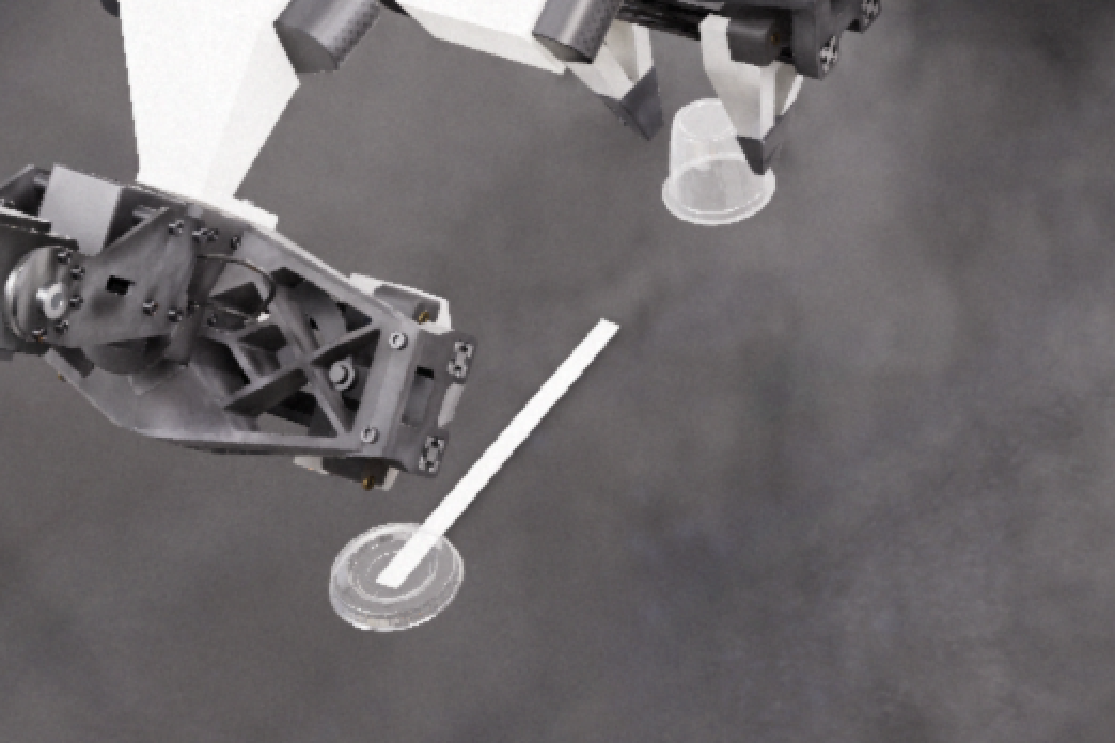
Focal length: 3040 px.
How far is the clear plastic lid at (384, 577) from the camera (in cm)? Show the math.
Real size ≈ 4.6 cm
Edges: (331, 577), (463, 577)
Size in the image = 463 - 331 = 132 px
Depth = focal length * real size / size in the image = 3040 * 4.6 / 132 = 105.9 cm
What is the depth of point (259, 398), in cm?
90.7
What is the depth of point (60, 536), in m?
1.105
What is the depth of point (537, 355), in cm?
113.3
